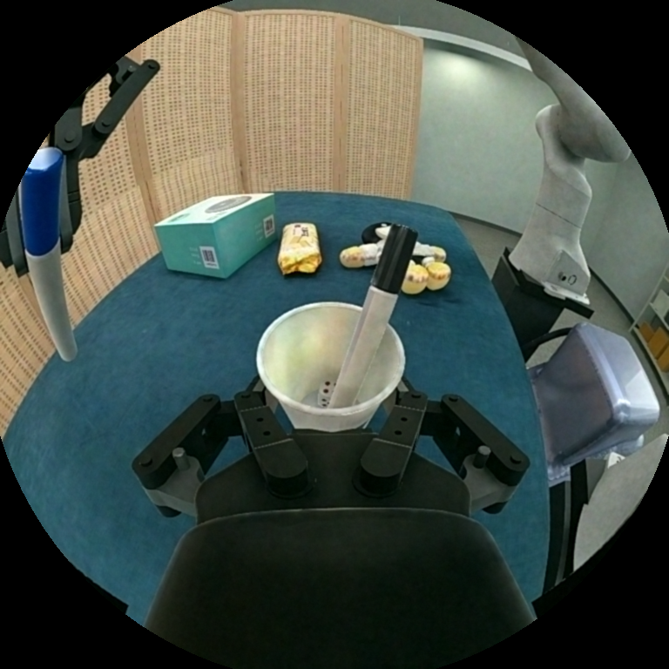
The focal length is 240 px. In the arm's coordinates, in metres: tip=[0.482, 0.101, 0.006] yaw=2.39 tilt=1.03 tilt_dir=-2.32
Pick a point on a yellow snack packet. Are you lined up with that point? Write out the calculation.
Yellow snack packet: pixel (297, 244)
Going straight down, the gripper lands at: (330, 397)
Offset right in the image ≈ -0.051 m
Offset up in the image ≈ 0.263 m
Image right, in the arm's axes = (cos(yaw), sin(yaw)) = (cos(2.39), sin(2.39)) = (-0.731, 0.683)
Image up, in the arm's axes = (-sin(yaw), cos(yaw)) = (-0.683, -0.731)
Move = offset right × image right + offset up × image up = -0.051 × (-0.731, 0.683) + 0.263 × (-0.683, -0.731) = (-0.142, -0.227) m
Target = tip + move = (0.482, 0.101) + (-0.142, -0.227) = (0.340, -0.126) m
Length of the move = √((-0.142)² + (-0.227)²) = 0.268 m
Lined up (within 0.02 m)? 0.268 ≥ 0.02, so no
